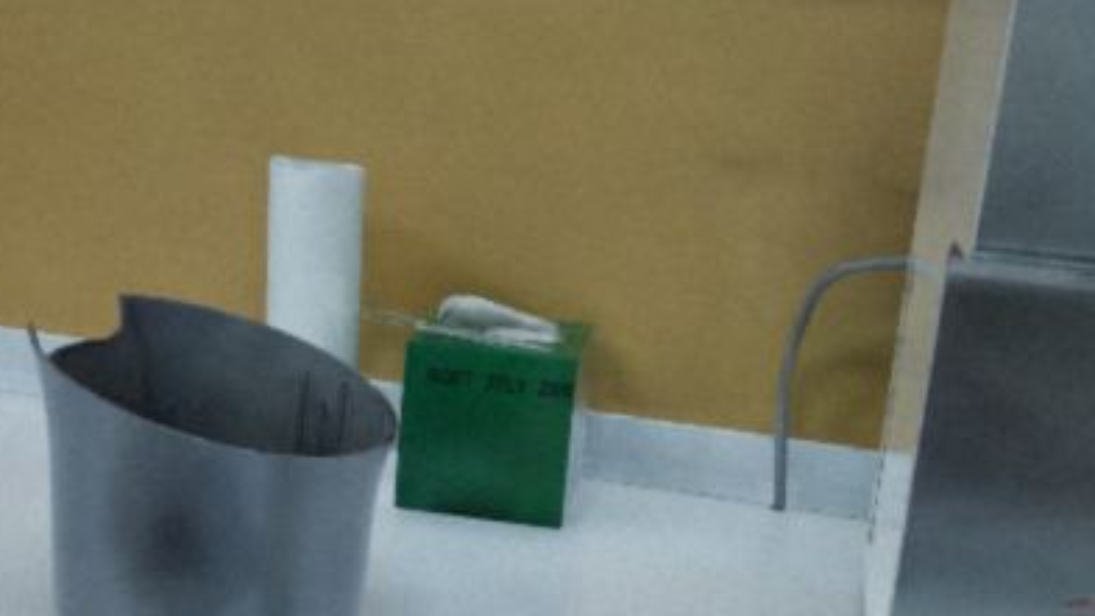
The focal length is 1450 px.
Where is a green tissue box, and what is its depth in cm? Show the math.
Location: (522, 441)
Edges: (459, 515), (475, 329)
Apparent size = sqrt((475 - 459)^2 + (515 - 329)^2) = 187 px
Physical size: about 12.5 cm
Depth = focal length * physical size / apparent size = 1450 * 12.5 / 187 = 96.9 cm
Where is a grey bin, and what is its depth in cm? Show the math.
Location: (238, 581)
Edges: (50, 524), (376, 500)
Apparent size = sqrt((376 - 50)^2 + (524 - 500)^2) = 327 px
Physical size: about 14.6 cm
Depth = focal length * physical size / apparent size = 1450 * 14.6 / 327 = 64.7 cm
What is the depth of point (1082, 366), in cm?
65.6
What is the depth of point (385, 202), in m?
1.08
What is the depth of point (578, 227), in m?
1.06
